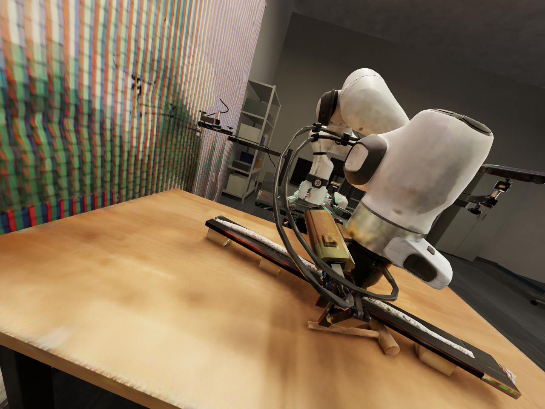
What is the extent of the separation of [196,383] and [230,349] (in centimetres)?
5.7

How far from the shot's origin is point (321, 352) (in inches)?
12.11

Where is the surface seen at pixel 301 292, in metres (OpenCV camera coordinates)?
(0.070, 0.212, 0.428)

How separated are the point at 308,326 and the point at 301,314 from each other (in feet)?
0.106

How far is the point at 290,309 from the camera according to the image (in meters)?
0.373

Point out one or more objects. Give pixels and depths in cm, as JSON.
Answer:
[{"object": "white strip", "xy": [386, 306], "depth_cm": 37.3}, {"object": "long black board", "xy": [438, 358], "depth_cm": 34.2}]

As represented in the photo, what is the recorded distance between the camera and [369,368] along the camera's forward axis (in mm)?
308

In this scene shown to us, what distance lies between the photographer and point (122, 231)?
0.435 metres

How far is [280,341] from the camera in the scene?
0.996 ft

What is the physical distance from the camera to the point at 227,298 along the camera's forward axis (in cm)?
34.9

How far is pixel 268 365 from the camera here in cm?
26.6

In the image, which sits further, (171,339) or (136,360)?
(171,339)

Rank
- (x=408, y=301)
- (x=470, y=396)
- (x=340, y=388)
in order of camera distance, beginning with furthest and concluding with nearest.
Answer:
(x=408, y=301), (x=470, y=396), (x=340, y=388)

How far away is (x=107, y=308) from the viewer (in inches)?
10.61

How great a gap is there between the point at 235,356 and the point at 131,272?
244 millimetres

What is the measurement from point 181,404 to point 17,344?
211 millimetres

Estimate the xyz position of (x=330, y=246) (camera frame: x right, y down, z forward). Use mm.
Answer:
(70, 51, 215)

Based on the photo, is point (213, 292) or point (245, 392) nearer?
point (245, 392)
